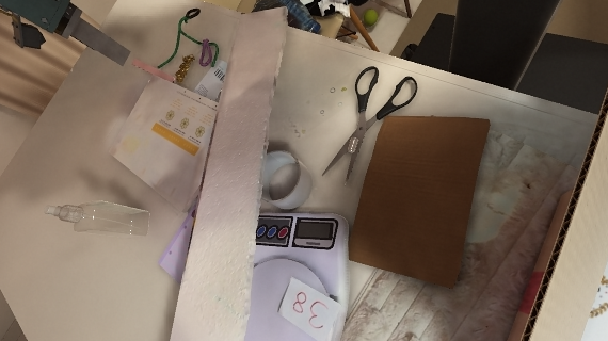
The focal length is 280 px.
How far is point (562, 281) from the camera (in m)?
0.128
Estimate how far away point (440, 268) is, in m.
0.335
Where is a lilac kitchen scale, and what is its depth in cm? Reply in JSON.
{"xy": [292, 244], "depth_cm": 39.1}
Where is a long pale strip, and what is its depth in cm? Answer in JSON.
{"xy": [203, 317], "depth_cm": 29.9}
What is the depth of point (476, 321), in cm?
31.7
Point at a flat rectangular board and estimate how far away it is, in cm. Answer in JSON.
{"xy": [431, 192], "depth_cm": 36.2}
